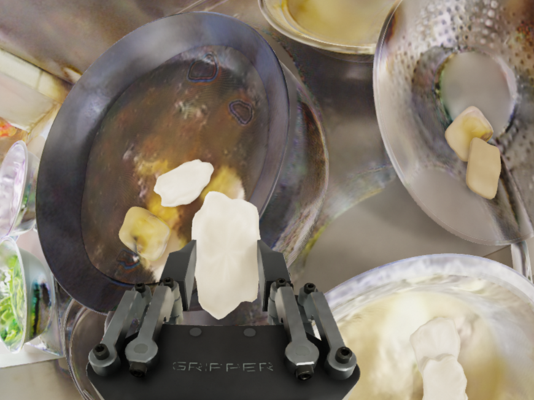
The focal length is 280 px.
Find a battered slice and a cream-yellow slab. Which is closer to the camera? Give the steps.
Battered slice: at (238, 224), depth ≈ 18.0 cm
Cream-yellow slab: at (465, 132), depth ≈ 26.6 cm
Comparison: 18.0 < 26.6
Closer to the camera: battered slice
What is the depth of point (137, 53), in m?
0.372
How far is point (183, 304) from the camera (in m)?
0.138
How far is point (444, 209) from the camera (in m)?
0.244
